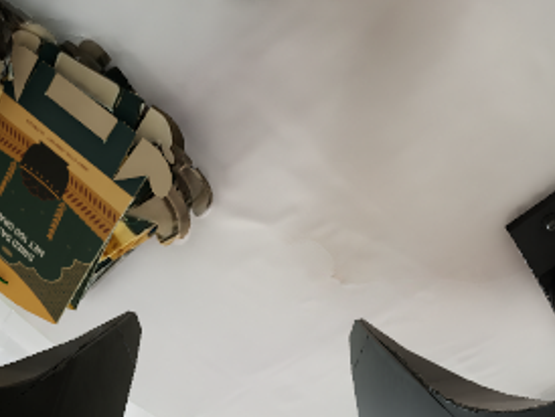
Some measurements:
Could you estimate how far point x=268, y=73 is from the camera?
Looks like 32.3 cm.
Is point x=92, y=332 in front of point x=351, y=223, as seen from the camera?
Yes
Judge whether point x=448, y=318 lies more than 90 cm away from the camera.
No
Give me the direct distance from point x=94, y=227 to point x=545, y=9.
Roughly 38.4 cm.
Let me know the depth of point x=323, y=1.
Close to 29.5 cm.
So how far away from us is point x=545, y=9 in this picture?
Point x=545, y=9 sits about 27.7 cm away.
